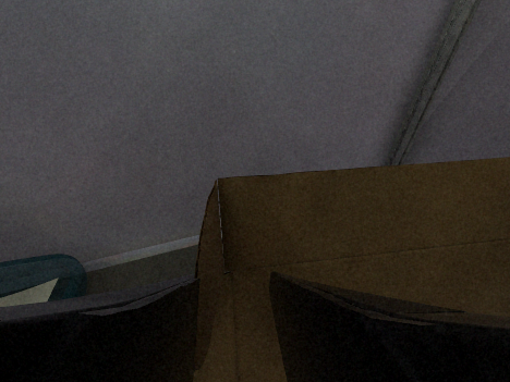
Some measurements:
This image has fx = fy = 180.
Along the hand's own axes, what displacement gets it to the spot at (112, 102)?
About 19.3 cm to the left, 8.6 cm up and 24.6 cm forward.

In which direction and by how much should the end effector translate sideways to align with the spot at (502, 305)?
My estimate is 22.3 cm to the right.

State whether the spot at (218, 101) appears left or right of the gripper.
Left for the spot at (218, 101).

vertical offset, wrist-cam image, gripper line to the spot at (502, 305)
Looks like 8.6 cm down.

